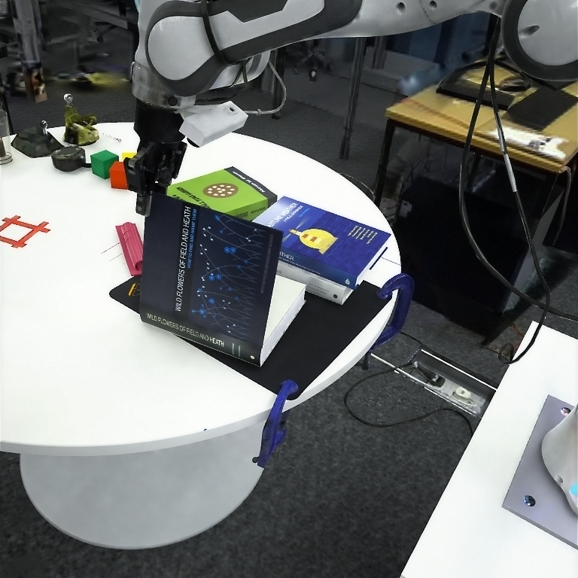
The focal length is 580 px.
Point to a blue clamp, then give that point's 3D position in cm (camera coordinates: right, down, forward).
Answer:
[272,438], at (-2.6, 23.8, 93.0)

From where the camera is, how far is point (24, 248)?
1.196 m

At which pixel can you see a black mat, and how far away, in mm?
(304, 346), 1033 mm

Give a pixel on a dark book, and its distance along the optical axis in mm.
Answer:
(196, 291), 957 mm

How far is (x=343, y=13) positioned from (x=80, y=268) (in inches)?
30.75

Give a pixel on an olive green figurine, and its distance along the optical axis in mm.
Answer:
(75, 128), 1581 mm

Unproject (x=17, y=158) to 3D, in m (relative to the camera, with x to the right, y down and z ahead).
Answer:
(-0.703, -0.338, 1.508)

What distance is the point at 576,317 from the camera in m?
0.787

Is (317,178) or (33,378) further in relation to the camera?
(317,178)

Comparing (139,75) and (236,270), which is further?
(236,270)

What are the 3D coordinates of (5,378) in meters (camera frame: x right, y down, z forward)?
(-0.445, 0.141, 0.916)

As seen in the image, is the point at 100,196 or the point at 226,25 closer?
the point at 226,25

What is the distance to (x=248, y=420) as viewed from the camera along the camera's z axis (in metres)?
0.903

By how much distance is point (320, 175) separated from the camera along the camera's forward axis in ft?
5.198

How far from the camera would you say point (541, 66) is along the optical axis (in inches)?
20.33

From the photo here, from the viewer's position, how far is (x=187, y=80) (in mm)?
655

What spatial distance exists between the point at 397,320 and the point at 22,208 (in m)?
0.874

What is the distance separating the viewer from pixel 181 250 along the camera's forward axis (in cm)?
93.9

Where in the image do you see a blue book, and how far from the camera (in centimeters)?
[308, 229], 120.6 centimeters

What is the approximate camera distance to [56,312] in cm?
104.9

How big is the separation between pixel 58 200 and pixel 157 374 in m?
0.625

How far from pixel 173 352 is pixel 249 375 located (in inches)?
5.48
